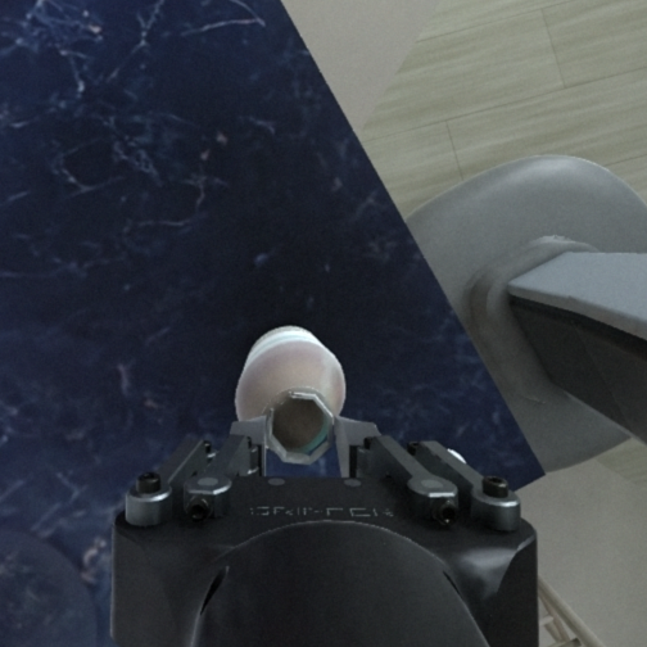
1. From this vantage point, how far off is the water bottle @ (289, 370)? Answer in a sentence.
The z-distance from the camera to the water bottle @ (289, 370) is 0.257m.
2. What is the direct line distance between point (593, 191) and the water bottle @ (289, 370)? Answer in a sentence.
The segment joining point (593, 191) and the water bottle @ (289, 370) has a length of 0.888m.
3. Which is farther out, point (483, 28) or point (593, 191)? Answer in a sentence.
In terms of distance to the camera, between point (483, 28) and point (593, 191) the larger belongs to point (483, 28).
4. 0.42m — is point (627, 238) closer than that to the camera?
Nope
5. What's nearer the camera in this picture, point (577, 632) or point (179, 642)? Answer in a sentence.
Measured from the camera, the closer of point (577, 632) and point (179, 642) is point (179, 642).
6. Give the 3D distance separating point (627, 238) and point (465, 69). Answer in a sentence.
distance from point (627, 238) to point (465, 69) is roughly 0.531m
